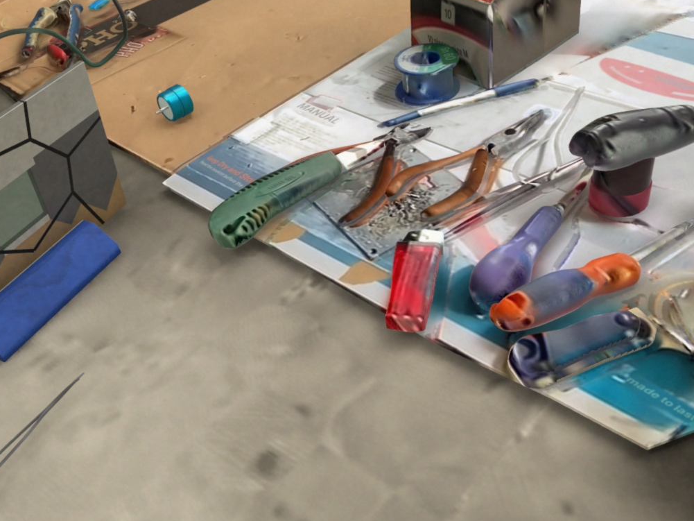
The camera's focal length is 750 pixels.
Input: From where this photo was taken, how far away is the green utility knife at (x=256, y=200)?
A) 962 mm B) 515 mm
Output: B) 515 mm
Input: What distance is the blue pen at (x=466, y=100) from the camera at?
A) 603 mm B) 300 mm C) 1213 mm
Output: A) 603 mm
Input: Which is nearer to us in this shot, the point at (x=625, y=300) or the point at (x=579, y=77)?
A) the point at (x=579, y=77) B) the point at (x=625, y=300)
Output: B) the point at (x=625, y=300)
Input: Is the orange handled long nose pliers at (x=508, y=136) farther from the camera than the point at (x=444, y=300)?
A) No B) Yes
Output: B) Yes
Input: From where this photo was taken, how far away is the point at (x=347, y=218)?
A) 2167 mm B) 507 mm C) 1049 mm
Output: B) 507 mm
